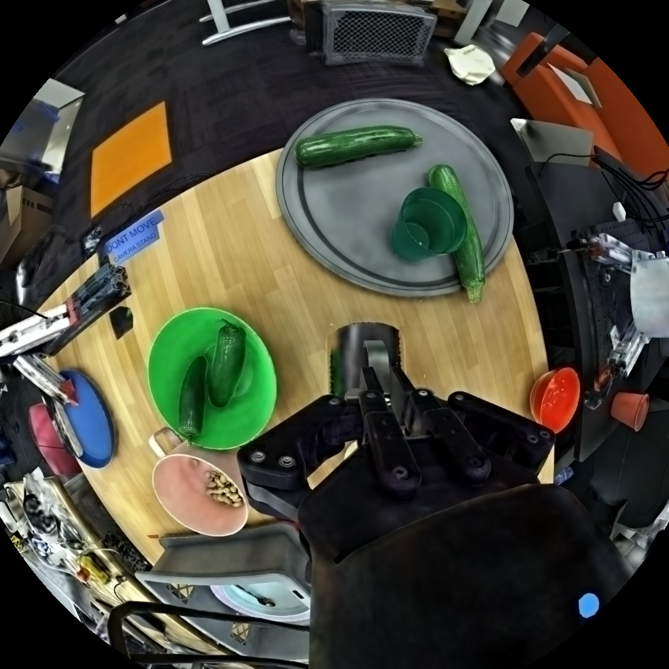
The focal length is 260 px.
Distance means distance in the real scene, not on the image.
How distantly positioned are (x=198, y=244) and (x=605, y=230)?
72.8 cm

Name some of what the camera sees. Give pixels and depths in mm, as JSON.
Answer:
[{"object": "dark green cup", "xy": [428, 228], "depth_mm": 311}, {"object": "blue plate", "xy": [92, 427], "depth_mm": 308}, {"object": "salmon cup", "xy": [620, 409], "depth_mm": 302}, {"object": "green vegetable", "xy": [218, 385], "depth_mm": 273}, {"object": "red bowl", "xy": [561, 391], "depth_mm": 332}]

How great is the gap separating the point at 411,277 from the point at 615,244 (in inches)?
15.99

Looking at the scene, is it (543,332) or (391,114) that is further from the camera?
(543,332)

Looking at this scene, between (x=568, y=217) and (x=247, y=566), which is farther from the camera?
(x=568, y=217)

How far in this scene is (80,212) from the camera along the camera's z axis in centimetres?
92.1

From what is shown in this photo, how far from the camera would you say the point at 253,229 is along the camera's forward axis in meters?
0.311

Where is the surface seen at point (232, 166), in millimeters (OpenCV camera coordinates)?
(-464, -768, 976)

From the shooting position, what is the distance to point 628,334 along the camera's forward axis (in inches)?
11.45

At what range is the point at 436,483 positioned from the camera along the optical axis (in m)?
0.069

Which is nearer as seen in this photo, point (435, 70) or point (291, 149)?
point (291, 149)

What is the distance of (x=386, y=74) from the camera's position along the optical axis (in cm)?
97.6

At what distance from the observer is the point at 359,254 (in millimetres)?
318

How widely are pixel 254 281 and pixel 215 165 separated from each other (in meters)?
1.073

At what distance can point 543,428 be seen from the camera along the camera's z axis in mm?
85

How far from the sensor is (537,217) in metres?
1.072

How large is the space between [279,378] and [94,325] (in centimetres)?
32.6

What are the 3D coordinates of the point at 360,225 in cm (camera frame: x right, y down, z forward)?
(3.3, -13.8, 31.6)
